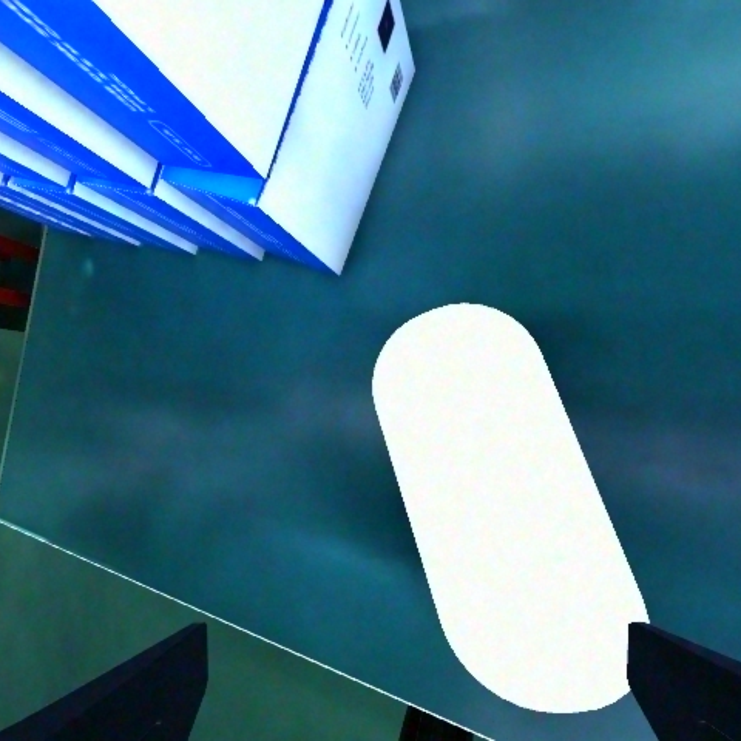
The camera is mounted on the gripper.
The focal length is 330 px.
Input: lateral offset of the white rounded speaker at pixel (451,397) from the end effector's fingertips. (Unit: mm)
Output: Right 26 mm.
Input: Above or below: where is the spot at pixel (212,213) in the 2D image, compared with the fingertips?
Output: Above.
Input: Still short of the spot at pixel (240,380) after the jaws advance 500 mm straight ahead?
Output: No.
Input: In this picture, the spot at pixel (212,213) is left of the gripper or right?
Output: Left.
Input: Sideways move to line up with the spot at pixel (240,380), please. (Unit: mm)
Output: Left 132 mm.
